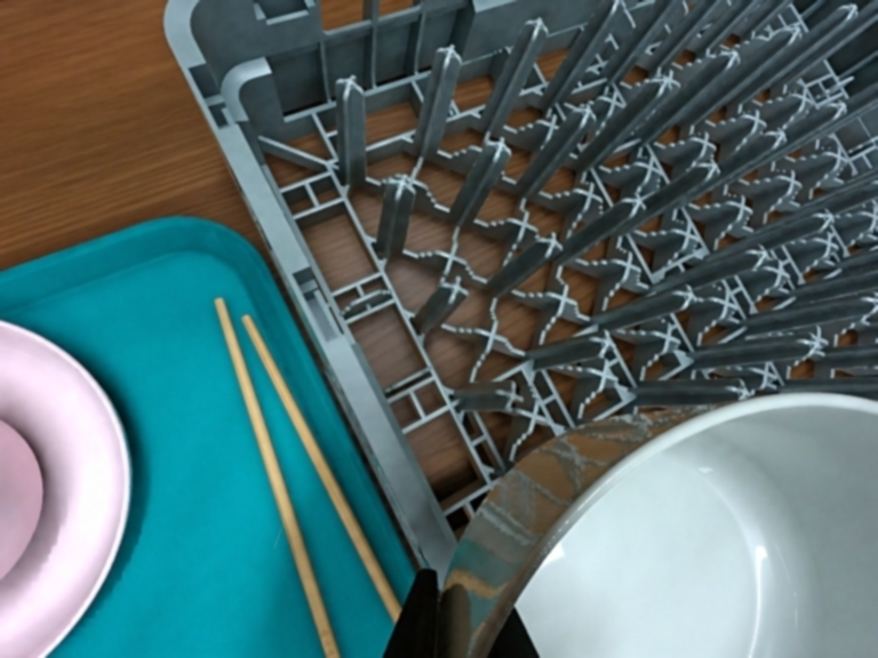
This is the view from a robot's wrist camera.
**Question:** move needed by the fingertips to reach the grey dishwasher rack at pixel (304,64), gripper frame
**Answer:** 8.3 centimetres left, 14.2 centimetres up, 22.8 centimetres forward

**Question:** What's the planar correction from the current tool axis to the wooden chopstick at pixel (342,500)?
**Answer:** 5.7 centimetres left, 9.3 centimetres down

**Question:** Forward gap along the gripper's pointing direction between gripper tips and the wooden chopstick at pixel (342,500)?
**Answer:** 12.4 centimetres

